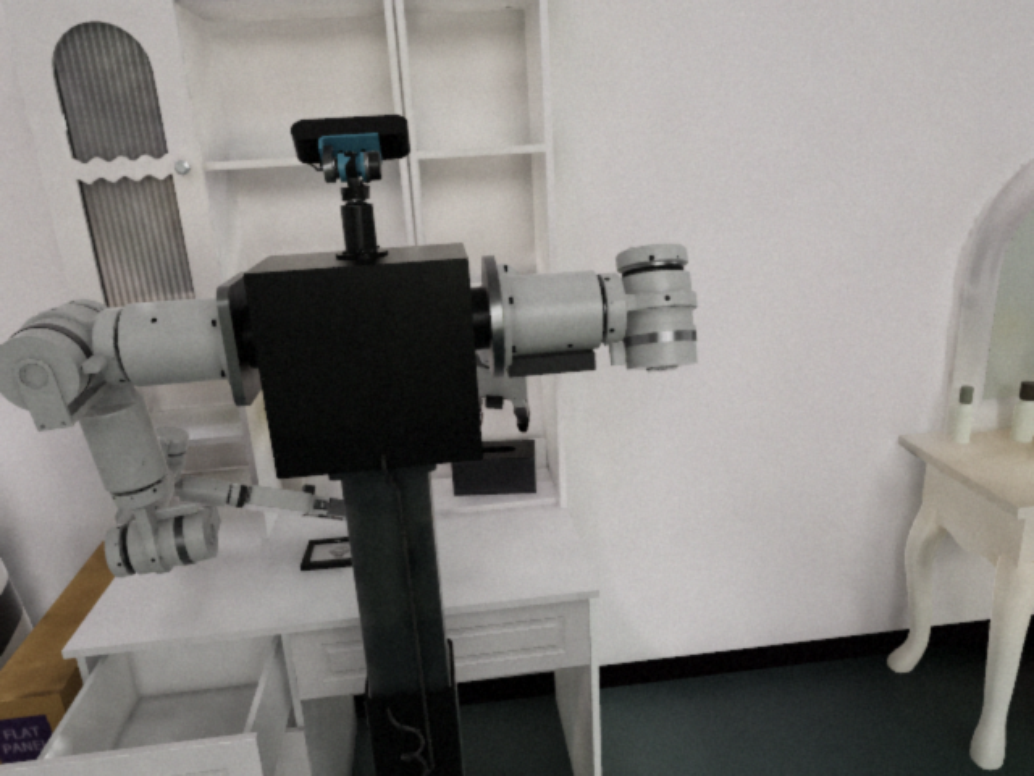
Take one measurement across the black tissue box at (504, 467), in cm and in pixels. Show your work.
True size ≈ 21.1 cm
Edges: (451, 469), (536, 466)
Size in the image = √((536 − 451)² + (469 − 466)²) = 85 px
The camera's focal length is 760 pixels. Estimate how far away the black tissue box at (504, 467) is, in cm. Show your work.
Depth = focal length × true size ÷ size in the image = 760 × 21.1 ÷ 85 = 188.7 cm
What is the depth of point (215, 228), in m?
1.584
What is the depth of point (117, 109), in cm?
147.3
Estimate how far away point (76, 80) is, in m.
1.450
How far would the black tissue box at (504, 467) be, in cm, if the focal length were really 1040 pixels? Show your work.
Depth = focal length × true size ÷ size in the image = 1040 × 21.1 ÷ 85 = 258.2 cm
